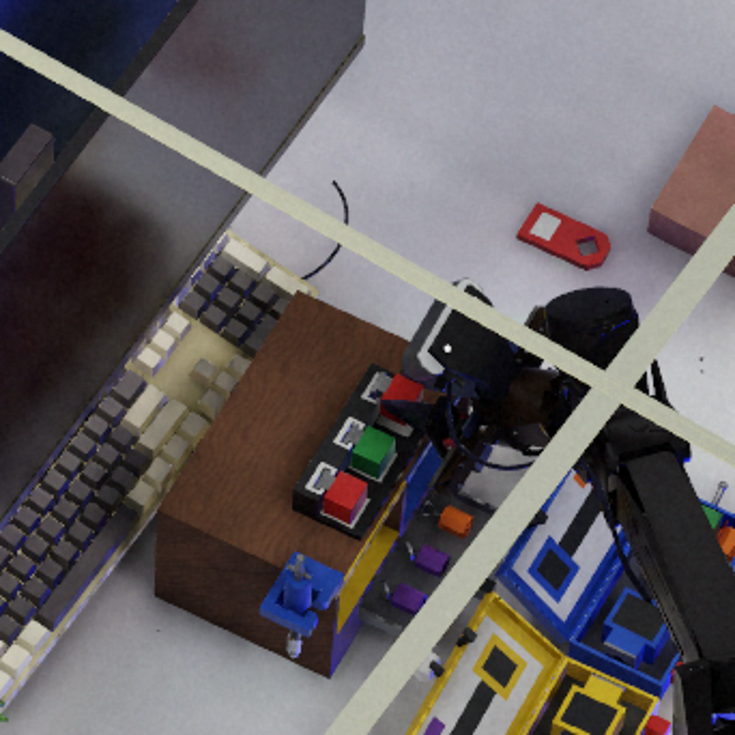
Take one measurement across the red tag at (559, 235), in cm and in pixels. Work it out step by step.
Real size ≈ 6.9 cm
Opposite edges: (526, 220), (607, 257)
Size in the image = √((607 - 526)² + (257 - 220)²) = 89 px
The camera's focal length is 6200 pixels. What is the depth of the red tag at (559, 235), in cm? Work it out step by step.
Distance from the camera = focal length · real size / size in the image = 6200 · 6.9 / 89 = 480.7 cm
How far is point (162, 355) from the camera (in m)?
4.64
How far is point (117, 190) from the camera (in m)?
4.28
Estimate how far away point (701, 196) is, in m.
4.73
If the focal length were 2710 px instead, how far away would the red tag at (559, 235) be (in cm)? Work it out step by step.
Distance from the camera = focal length · real size / size in the image = 2710 · 6.9 / 89 = 210.1 cm
